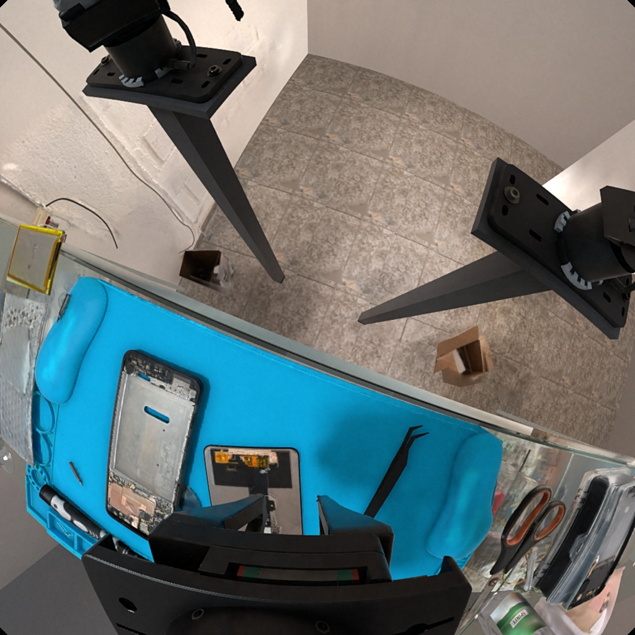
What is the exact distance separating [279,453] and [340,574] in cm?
15.7

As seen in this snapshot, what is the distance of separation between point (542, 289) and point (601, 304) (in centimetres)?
7.5

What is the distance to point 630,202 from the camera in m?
0.111

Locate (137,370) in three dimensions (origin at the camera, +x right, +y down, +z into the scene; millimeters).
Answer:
(-137, 41, 204)

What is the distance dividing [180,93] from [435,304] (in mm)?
522

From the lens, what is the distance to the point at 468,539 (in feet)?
0.632

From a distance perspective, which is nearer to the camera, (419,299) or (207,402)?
(207,402)

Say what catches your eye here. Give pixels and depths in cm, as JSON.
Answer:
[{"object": "scissors", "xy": [520, 546], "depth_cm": 20.2}, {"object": "black tweezers", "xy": [383, 494], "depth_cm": 20.3}, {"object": "bubble wrap pouch", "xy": [25, 342], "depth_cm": 20.5}, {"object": "rectangular case", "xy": [590, 474], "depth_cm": 20.4}]

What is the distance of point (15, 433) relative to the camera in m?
0.196

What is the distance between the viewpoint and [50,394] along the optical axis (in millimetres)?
197

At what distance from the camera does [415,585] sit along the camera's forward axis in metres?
0.048

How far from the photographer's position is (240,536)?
0.069 meters

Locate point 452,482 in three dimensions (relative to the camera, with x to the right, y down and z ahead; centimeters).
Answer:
(10.8, 13.2, 20.4)

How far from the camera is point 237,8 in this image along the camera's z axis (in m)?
0.171

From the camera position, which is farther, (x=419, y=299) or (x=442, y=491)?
(x=419, y=299)

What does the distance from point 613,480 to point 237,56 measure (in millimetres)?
579

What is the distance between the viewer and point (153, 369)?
7.93 inches
